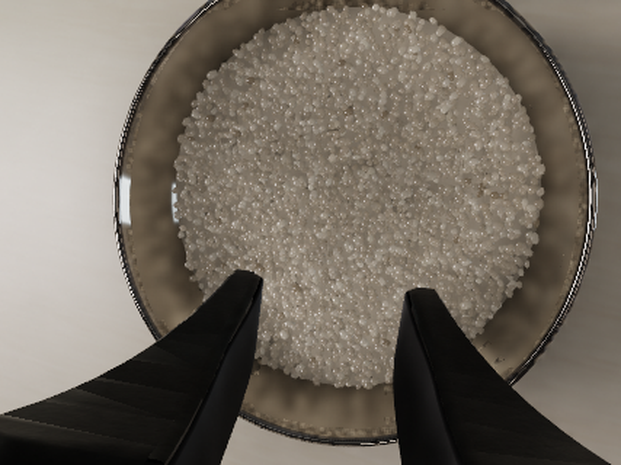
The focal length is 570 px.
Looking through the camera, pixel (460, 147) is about 18 centimetres away.
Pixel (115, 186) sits 18 centimetres from the camera.
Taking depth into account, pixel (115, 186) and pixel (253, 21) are 7 centimetres apart.
